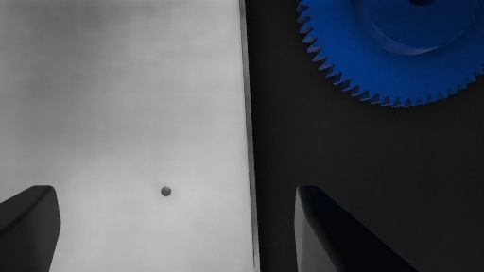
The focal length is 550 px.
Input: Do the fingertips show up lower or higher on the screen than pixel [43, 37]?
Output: In the photo, the fingertips appear lower than pixel [43, 37].
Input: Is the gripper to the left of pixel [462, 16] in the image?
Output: Yes.
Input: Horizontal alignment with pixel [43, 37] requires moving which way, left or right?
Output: Going by the photo, left.
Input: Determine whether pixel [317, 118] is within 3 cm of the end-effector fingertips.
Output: No.
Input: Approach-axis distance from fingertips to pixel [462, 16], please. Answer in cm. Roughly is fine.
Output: Pixel [462, 16] is 5 cm ahead.
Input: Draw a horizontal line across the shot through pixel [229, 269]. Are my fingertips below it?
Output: No.
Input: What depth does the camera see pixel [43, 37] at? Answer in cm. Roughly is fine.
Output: It's 14 cm away.
